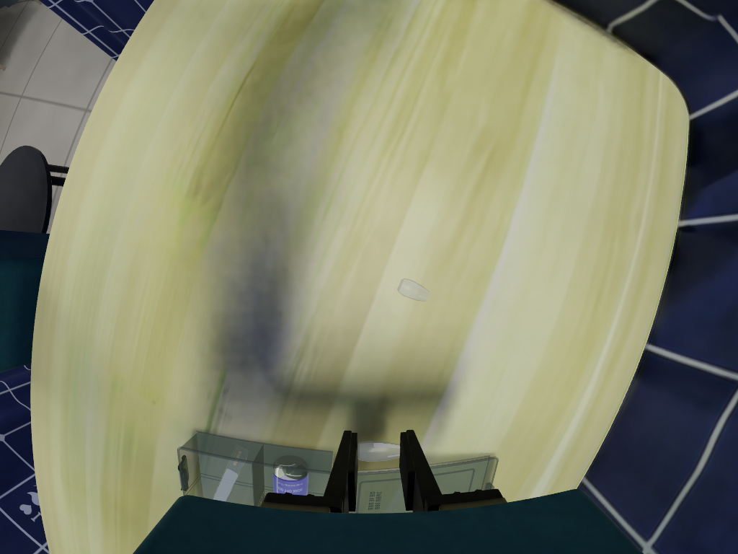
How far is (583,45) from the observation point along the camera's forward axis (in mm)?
260

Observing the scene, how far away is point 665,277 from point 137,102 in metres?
0.538

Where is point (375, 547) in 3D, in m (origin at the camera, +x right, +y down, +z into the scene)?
(0.002, 0.071, 0.076)

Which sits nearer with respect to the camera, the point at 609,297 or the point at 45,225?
the point at 609,297

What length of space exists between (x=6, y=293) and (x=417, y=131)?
0.447 meters

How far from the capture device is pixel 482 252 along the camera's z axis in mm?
268

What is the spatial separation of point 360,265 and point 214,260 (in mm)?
117

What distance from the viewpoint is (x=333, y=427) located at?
272 millimetres

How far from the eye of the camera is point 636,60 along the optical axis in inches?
10.26

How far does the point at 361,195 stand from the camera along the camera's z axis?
266 millimetres

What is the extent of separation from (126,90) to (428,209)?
12.22 inches

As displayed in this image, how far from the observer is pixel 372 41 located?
0.260 m

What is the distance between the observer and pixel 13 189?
539mm

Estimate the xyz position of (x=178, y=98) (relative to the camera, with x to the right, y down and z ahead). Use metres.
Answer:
(-0.170, -0.159, 0.261)

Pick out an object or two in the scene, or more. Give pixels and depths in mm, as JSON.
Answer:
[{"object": "clear false nail", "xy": [421, 291], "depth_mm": 266}]

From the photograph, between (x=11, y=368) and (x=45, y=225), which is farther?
(x=45, y=225)

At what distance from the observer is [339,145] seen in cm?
26.4
